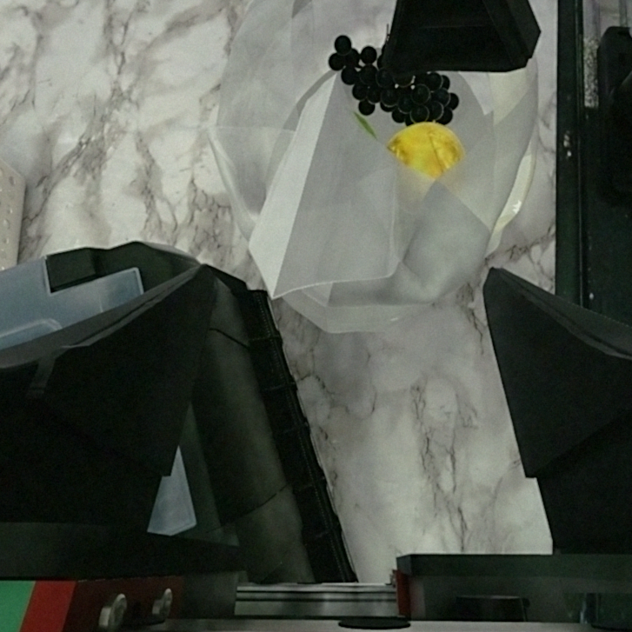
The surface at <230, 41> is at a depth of 48cm.
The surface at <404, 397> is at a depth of 38cm.
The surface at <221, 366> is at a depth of 20cm.
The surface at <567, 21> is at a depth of 47cm.
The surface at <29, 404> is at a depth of 8cm.
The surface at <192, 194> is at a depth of 43cm.
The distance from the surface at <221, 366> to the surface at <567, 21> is 56cm.
